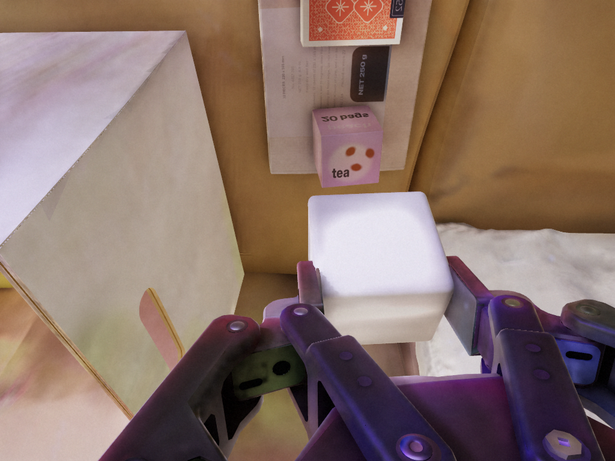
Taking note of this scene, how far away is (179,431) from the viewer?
82mm

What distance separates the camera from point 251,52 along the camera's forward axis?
43.3cm

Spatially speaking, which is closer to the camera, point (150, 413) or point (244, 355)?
point (150, 413)

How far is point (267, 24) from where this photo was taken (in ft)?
1.276

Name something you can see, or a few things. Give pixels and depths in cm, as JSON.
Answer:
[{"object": "small pink box", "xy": [346, 146], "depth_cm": 41.2}, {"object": "white rounded block", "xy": [378, 298], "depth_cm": 15.2}]

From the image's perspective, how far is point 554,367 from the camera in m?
0.090

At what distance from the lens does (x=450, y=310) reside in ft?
0.516

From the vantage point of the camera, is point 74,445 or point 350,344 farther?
point 74,445

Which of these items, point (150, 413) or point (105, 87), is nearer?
point (150, 413)

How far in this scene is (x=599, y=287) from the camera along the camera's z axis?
18.42 inches

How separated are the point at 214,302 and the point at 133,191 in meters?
0.194

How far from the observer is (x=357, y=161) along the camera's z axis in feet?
1.390

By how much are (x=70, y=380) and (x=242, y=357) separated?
0.457m

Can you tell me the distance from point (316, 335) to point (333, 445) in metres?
0.033

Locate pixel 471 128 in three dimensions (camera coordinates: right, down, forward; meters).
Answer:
(0.193, -0.120, 0.500)

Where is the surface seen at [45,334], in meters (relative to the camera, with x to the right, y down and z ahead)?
(-0.320, 0.127, 0.517)

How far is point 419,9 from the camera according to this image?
0.397 meters

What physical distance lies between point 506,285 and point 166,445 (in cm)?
45.7
